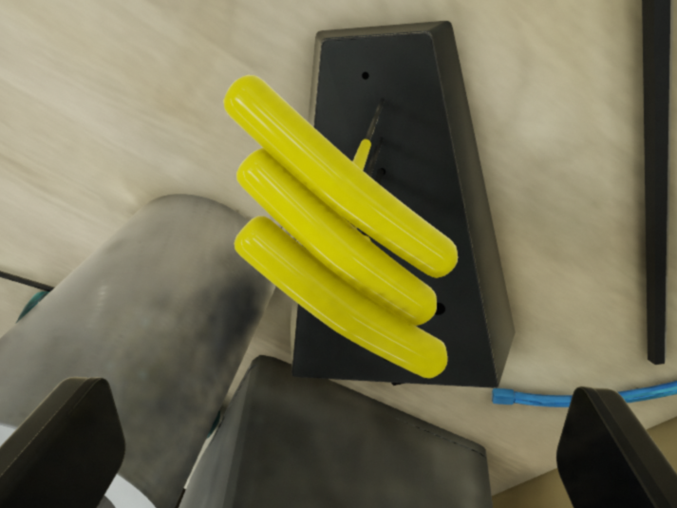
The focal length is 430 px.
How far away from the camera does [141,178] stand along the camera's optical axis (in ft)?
0.866

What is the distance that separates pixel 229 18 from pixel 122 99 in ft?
0.254

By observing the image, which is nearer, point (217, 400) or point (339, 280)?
point (339, 280)

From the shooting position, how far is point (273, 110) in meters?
0.112

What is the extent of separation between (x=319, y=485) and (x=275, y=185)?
0.238m

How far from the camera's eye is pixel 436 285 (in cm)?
22.8

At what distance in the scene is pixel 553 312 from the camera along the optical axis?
267 mm

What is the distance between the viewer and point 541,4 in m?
0.173

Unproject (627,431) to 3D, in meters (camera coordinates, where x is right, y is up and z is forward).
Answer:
(0.045, -0.028, 0.065)

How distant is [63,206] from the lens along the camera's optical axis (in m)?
0.289

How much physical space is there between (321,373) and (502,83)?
19.3cm

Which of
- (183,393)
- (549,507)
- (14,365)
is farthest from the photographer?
(549,507)

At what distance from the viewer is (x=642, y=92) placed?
0.606 ft

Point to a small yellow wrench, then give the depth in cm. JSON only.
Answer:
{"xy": [378, 334], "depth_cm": 12.8}

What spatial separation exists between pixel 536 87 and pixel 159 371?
206mm

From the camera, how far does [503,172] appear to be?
0.717ft

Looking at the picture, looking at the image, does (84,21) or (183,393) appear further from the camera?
(84,21)

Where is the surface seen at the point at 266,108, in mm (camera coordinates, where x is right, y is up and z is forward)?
(-18, 37, 112)
